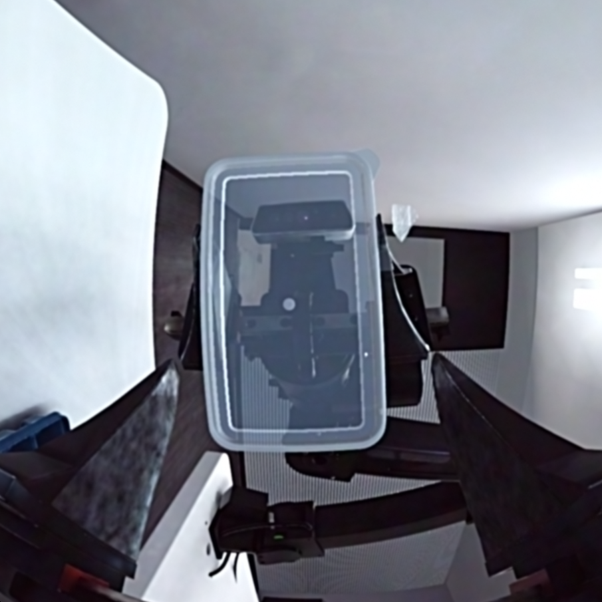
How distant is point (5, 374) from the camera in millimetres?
175

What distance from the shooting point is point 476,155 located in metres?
1.10

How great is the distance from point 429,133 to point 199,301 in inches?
44.02

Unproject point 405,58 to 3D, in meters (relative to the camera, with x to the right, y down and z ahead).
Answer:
(0.229, -0.545, 0.581)

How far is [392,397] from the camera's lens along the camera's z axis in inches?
9.83

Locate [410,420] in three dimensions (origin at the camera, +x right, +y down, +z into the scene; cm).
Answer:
(10.9, 12.5, 31.5)

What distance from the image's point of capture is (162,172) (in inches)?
60.04

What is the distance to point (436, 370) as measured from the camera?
103 mm

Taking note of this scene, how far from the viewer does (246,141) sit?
1.18m

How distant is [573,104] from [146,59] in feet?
3.81

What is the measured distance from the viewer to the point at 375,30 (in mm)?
495

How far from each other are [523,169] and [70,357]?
163.4 cm

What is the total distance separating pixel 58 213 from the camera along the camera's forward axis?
0.23 m

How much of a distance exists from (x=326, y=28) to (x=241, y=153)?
0.88 metres

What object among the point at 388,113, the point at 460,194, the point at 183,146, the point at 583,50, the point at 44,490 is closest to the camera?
the point at 44,490

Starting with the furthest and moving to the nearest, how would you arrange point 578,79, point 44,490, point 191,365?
point 578,79, point 191,365, point 44,490

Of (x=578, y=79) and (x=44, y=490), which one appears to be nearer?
(x=44, y=490)

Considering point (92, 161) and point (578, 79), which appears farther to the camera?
point (578, 79)

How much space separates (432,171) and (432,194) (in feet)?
1.52

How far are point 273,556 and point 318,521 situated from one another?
0.256ft

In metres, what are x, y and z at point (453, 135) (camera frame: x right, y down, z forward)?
(0.527, -0.565, 0.957)

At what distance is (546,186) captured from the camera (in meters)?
1.33

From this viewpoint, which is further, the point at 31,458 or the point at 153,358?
the point at 153,358
